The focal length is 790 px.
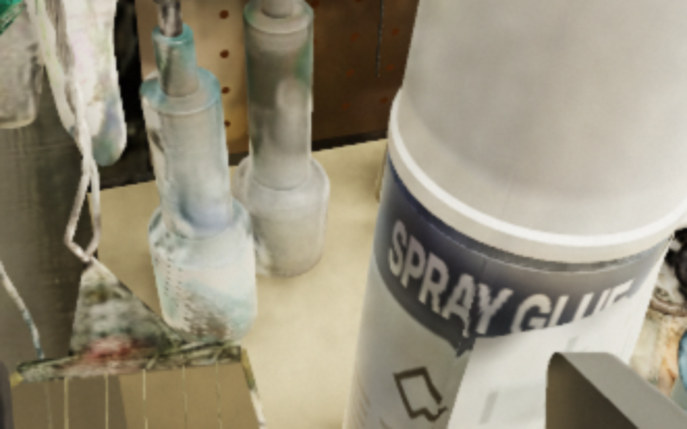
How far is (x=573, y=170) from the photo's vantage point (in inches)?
5.73

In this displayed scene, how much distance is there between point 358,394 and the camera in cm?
24.3

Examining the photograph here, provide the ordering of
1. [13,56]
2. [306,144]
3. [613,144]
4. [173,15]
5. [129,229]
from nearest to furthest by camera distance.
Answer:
[613,144] → [13,56] → [173,15] → [306,144] → [129,229]

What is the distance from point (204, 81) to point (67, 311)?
34.3 centimetres

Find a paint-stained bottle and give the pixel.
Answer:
(221, 260)

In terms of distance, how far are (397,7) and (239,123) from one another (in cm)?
11.5

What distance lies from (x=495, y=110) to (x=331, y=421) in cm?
23.4

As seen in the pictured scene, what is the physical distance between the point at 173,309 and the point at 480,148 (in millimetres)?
227

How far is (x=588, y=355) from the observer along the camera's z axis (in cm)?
8.0

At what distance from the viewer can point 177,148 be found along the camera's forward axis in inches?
11.13

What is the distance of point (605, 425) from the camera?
70mm

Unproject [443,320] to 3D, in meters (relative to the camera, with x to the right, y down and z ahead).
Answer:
(0.023, 0.024, 0.185)

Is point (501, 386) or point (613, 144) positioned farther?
point (501, 386)

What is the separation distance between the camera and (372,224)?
43.0 centimetres

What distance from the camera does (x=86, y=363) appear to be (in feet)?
0.732

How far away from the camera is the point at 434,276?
0.178 metres

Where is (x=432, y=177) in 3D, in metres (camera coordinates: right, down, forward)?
(0.018, -0.008, 0.164)

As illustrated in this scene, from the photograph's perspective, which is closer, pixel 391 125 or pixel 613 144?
pixel 613 144
